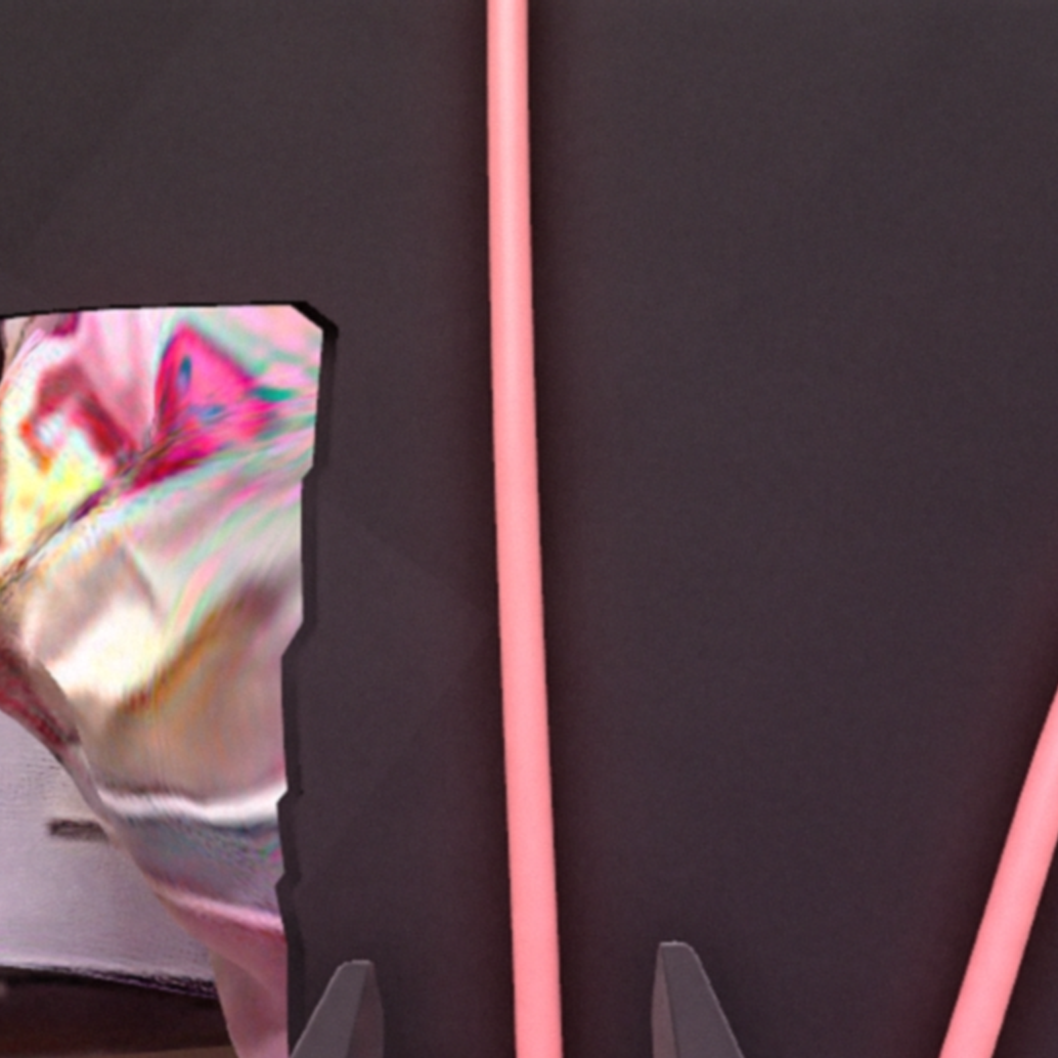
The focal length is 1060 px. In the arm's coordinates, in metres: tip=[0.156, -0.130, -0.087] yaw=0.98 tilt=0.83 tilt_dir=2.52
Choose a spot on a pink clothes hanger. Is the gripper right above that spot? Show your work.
Pink clothes hanger: pixel (540, 925)
Going straight down, the gripper lands at: (516, 955)
Gap right in the picture ≈ 0.004 m
Gap up in the picture ≈ 0.004 m
Picture right, in the arm's axes = (cos(yaw), sin(yaw)) = (cos(0.98), sin(0.98)) = (0.557, 0.830)
Picture up, in the arm's axes = (-sin(yaw), cos(yaw)) = (-0.830, 0.557)
Move = gap right × picture right + gap up × picture up = 0.004 × (0.557, 0.830) + 0.004 × (-0.830, 0.557) = (-0.001, 0.006) m
Target = tip + move = (0.156, -0.130) + (-0.001, 0.006) = (0.155, -0.124) m
Length of the move = √((-0.001)² + 0.006²) = 0.006 m
Lined up (within 0.02 m)? 0.006 < 0.02, so yes
